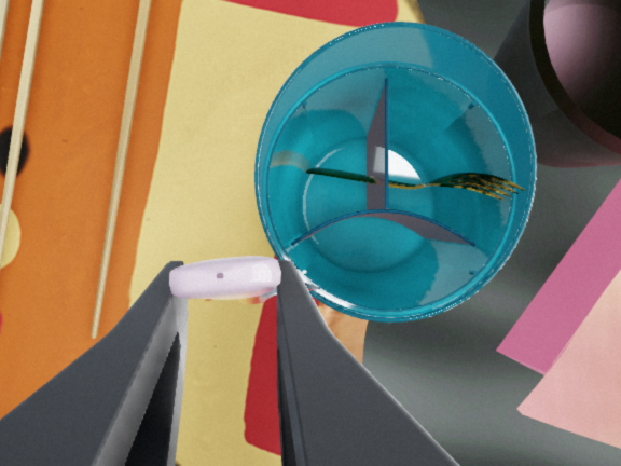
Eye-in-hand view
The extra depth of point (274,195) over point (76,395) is 0.261 m.
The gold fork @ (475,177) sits 0.346 m from the camera.
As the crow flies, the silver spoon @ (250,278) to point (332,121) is 0.284 m.
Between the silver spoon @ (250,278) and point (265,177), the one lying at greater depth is point (265,177).
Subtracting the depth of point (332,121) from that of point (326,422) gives -0.308 m.
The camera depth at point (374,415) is 0.096 m.
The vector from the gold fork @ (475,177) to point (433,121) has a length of 0.058 m.
